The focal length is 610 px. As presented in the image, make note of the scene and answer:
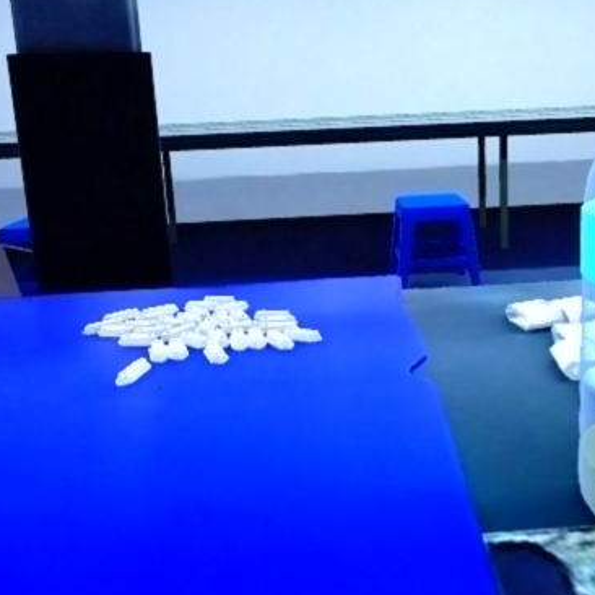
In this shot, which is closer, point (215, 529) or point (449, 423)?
point (215, 529)

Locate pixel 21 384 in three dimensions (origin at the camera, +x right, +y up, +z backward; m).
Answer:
(-0.181, -0.053, -0.456)

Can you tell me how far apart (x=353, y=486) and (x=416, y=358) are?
0.490ft

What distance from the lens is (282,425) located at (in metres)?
0.37

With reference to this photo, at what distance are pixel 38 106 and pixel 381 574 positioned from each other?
0.58 m

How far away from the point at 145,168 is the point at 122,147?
33 millimetres

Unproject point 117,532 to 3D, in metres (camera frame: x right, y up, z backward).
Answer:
(-0.073, -0.096, -0.293)

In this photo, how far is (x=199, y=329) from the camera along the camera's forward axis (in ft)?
1.66

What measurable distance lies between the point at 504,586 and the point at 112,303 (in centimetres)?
44.9

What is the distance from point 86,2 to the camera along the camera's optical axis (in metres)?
0.63

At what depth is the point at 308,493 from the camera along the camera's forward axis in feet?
1.00

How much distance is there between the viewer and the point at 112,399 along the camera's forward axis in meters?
0.42

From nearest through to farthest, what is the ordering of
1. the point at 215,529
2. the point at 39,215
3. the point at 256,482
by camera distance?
the point at 215,529 → the point at 256,482 → the point at 39,215

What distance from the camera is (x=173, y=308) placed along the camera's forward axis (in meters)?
0.56

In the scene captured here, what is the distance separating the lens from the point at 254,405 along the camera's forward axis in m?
0.40

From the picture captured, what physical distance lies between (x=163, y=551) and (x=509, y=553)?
13.9 centimetres

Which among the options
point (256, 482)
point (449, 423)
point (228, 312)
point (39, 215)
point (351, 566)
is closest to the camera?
point (351, 566)

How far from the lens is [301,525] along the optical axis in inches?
11.09

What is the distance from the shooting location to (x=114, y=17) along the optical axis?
641mm

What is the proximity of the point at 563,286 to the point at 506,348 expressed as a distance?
0.503 feet

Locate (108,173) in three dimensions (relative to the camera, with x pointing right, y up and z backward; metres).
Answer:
(-0.203, 0.140, -0.683)

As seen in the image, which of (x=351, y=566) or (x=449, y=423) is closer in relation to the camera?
(x=351, y=566)
